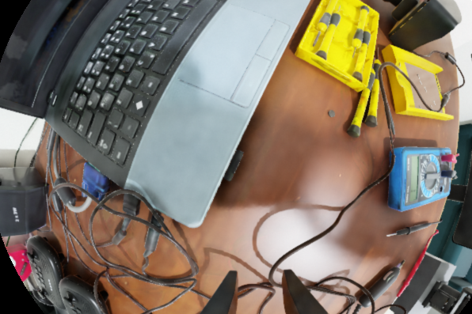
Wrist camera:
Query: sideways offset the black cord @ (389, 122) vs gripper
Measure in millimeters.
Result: right by 111 millimeters
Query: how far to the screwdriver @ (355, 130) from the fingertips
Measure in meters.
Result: roughly 0.14 meters
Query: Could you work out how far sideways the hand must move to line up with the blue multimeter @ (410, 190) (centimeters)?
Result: right by 16 centimeters
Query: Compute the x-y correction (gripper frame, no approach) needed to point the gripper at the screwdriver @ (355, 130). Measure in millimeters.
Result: right by 89 millimeters; up by 65 millimeters
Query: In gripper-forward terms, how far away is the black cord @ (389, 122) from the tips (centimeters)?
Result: roughly 6 centimeters
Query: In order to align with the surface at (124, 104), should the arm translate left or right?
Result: left
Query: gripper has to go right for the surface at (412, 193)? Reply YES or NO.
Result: YES
